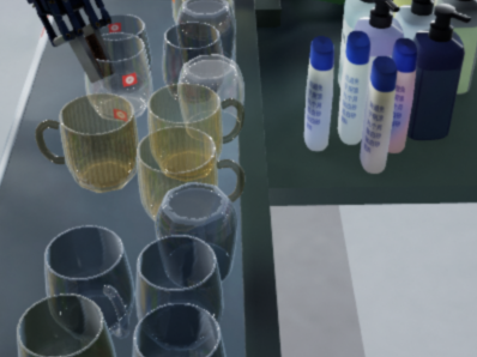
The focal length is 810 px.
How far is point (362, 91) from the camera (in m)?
1.05
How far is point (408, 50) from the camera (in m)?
1.00
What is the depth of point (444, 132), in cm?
110.4
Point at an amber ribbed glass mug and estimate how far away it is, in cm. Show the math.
Location: (95, 122)
Edge pixels: (79, 97), (98, 192)
Apparent size = √((98 - 79)² + (192 - 97)²) = 97 px
Physical size ≈ 11.7 cm
Depth = focal length × physical size / apparent size = 810 × 11.7 / 97 = 97.7 cm
